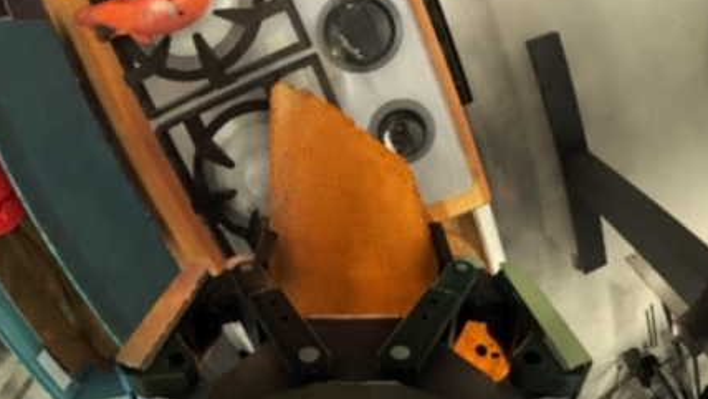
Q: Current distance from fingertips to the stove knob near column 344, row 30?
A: 14.0 centimeters away.
